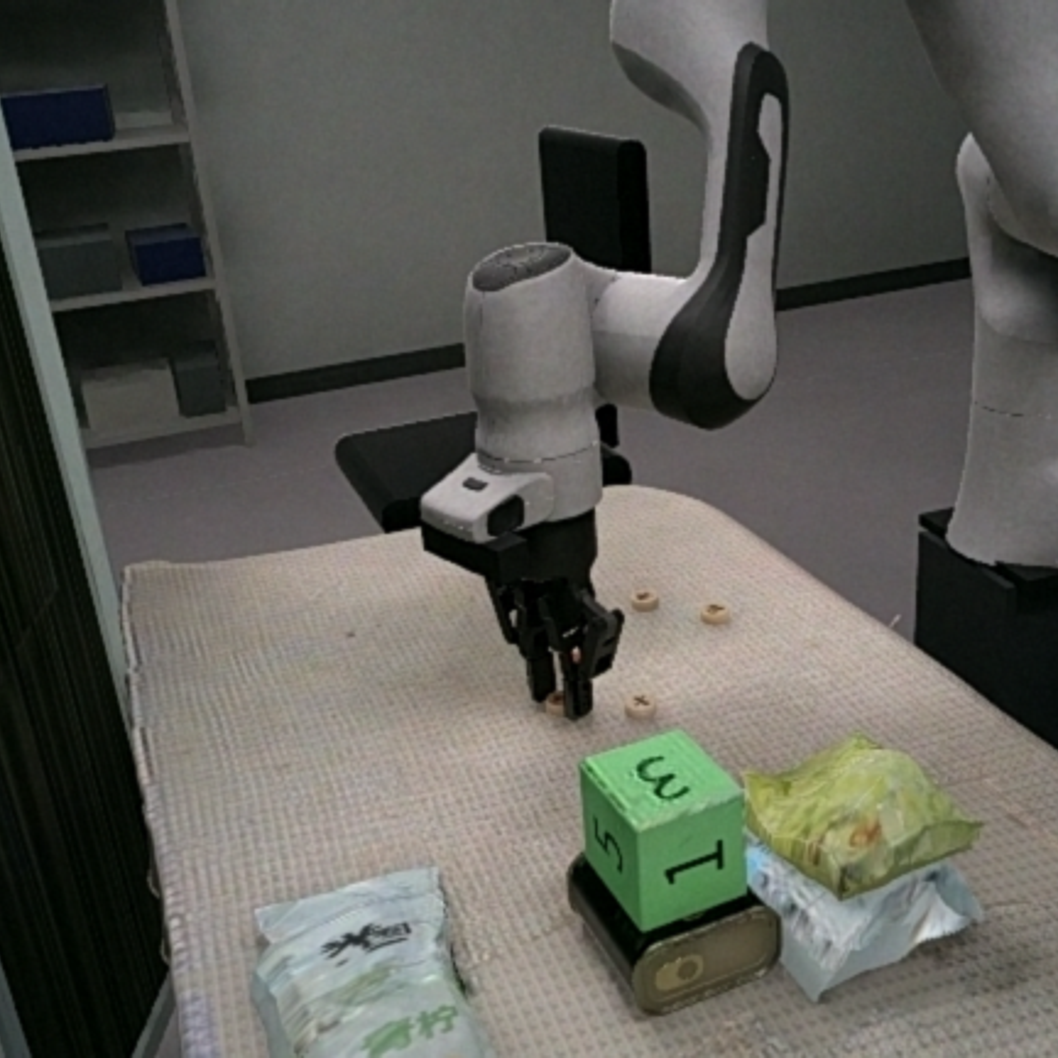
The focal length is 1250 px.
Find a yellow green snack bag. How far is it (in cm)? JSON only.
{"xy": [890, 819], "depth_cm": 69.8}
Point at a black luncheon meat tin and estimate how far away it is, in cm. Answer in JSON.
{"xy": [652, 966], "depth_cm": 66.3}
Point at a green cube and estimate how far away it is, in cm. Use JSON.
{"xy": [660, 848], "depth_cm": 64.8}
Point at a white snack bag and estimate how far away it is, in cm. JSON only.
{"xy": [929, 912], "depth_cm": 70.0}
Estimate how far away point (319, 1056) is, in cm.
63.7
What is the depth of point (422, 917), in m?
0.723
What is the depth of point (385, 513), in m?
2.002
